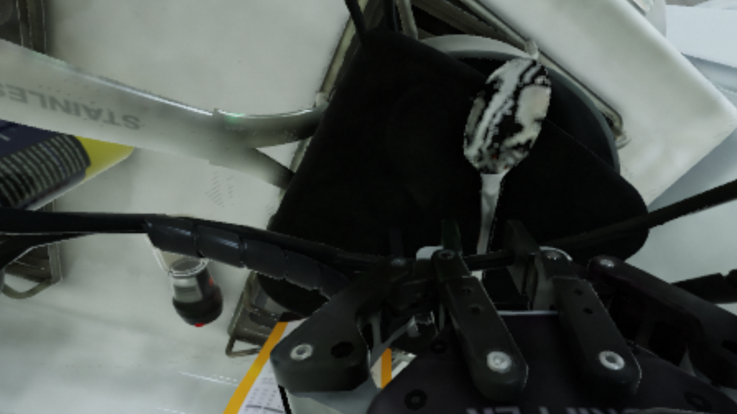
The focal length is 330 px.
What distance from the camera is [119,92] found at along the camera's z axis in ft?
0.469

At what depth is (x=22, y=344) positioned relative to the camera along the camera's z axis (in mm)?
430

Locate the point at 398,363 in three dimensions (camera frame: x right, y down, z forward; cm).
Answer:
(5.0, 22.1, 44.0)

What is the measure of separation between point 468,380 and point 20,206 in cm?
26.8

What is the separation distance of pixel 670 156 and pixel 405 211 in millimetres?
245

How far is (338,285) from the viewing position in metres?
0.141

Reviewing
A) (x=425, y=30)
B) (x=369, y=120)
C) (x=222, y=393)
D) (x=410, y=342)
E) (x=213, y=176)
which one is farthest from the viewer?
(x=222, y=393)

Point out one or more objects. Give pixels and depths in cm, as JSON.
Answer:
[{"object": "silver spoon", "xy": [515, 130], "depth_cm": 13.9}, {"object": "grate", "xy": [277, 316], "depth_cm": 36.1}, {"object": "kitchenware", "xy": [23, 96], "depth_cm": 14.1}]

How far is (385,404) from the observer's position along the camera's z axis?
6.8 centimetres

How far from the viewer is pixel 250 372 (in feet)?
0.992

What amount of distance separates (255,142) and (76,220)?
7.3 cm

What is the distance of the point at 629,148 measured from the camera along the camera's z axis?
0.249 meters

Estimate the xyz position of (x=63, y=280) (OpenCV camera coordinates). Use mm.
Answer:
(-315, 85, 424)

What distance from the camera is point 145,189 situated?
344 mm

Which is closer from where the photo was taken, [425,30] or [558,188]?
[558,188]

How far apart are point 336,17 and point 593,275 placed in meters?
0.227

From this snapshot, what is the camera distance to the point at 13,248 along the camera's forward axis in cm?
10.5

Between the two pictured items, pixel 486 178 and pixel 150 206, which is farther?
pixel 150 206
